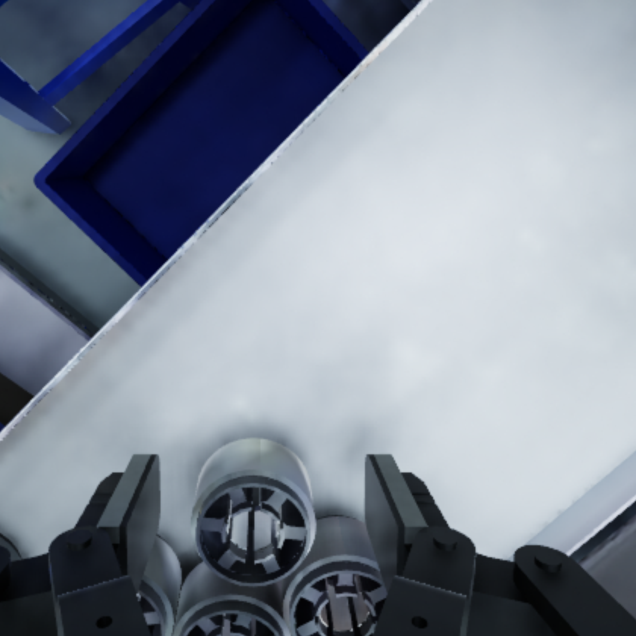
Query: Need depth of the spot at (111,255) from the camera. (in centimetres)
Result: About 82.0 centimetres from the camera.
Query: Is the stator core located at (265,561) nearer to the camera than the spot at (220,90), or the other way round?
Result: The stator core located at (265,561) is closest.
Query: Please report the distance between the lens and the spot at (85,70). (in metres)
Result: Maybe 0.747 metres.
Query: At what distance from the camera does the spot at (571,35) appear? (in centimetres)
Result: It's roughly 15.6 centimetres from the lens.
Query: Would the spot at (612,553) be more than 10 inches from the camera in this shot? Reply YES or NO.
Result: NO.
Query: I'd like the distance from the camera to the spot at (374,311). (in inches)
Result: 6.9 inches from the camera.
